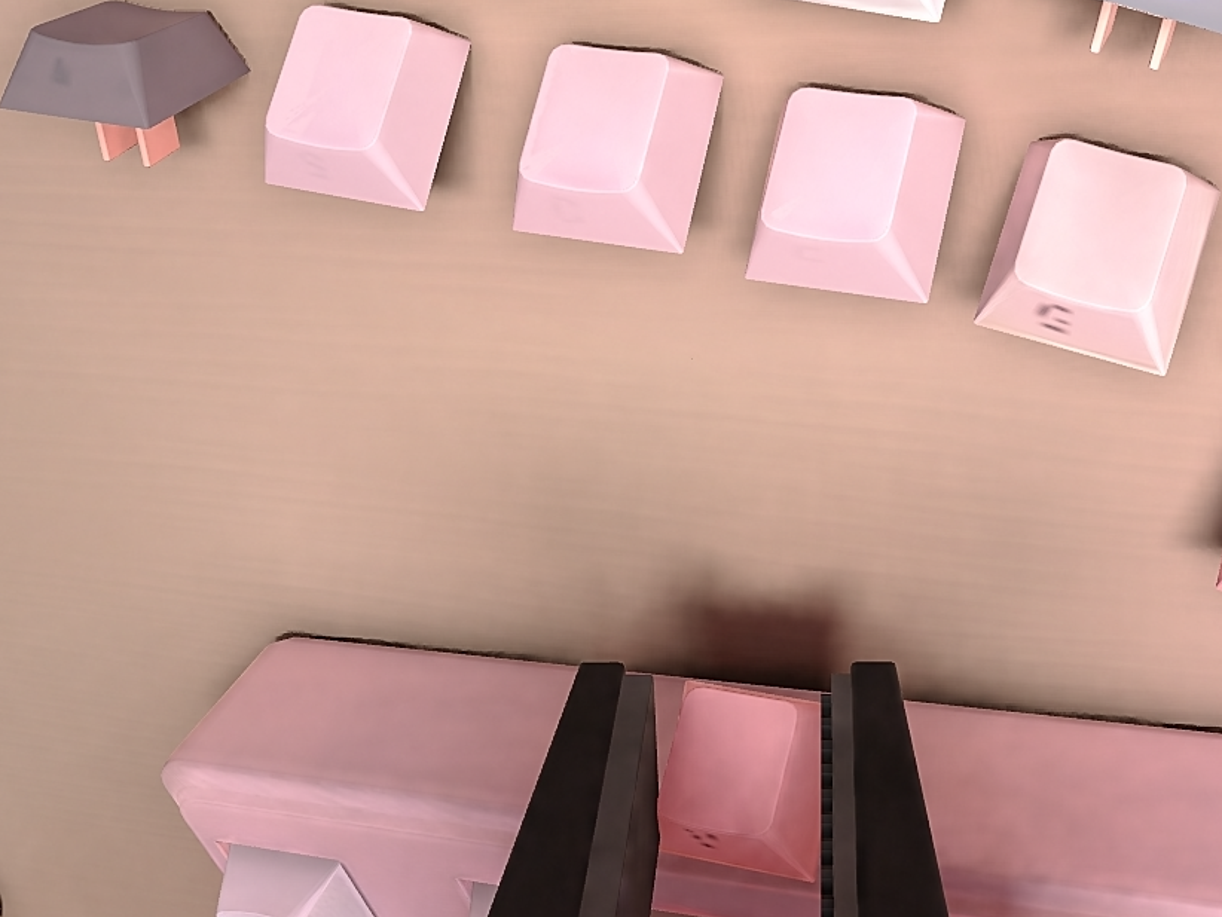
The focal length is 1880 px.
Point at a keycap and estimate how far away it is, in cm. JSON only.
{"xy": [101, 52], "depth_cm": 19.0}
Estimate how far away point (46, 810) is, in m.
0.326
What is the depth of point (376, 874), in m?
0.244
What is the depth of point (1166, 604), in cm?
21.0
